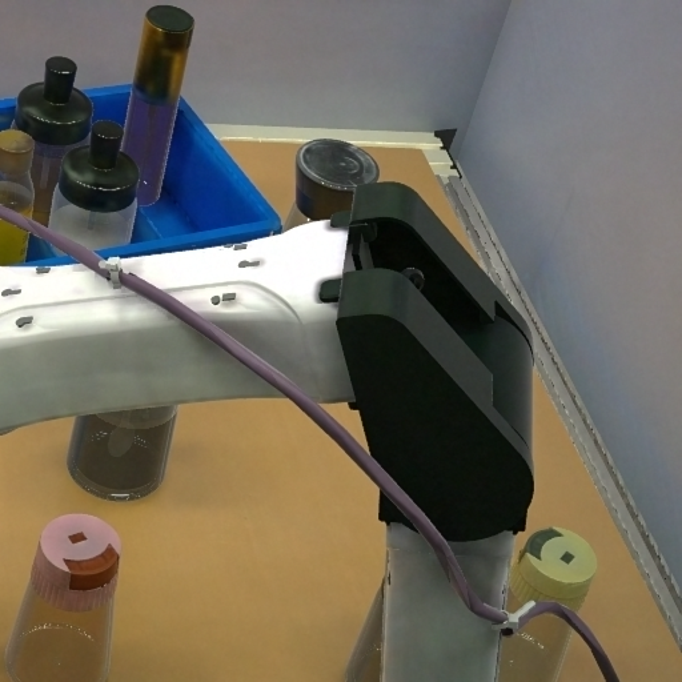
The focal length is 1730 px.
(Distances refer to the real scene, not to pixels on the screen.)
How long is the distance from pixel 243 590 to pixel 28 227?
1.386 feet

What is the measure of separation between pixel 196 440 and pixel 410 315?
0.59 metres

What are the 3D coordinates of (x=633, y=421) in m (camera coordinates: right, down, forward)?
(0.227, 0.063, 1.349)

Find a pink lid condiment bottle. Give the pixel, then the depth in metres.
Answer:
(49,650), 0.999 metres

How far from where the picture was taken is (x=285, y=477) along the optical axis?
3.990 ft

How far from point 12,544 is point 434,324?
1.716 feet

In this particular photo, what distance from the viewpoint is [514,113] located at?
154.3cm

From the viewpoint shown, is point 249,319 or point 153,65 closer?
point 249,319

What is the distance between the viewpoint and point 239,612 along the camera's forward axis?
3.653ft

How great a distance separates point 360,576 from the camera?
1162mm

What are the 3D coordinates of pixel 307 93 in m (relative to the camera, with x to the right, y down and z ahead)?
(-0.031, -0.222, 1.558)

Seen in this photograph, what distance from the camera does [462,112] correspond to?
1621 millimetres

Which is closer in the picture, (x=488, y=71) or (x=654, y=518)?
(x=654, y=518)

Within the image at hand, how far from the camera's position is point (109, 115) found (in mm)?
1390

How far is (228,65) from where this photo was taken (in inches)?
59.67

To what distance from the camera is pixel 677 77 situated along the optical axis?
4.231 feet

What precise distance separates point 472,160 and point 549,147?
0.16 meters

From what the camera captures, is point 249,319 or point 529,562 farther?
point 529,562
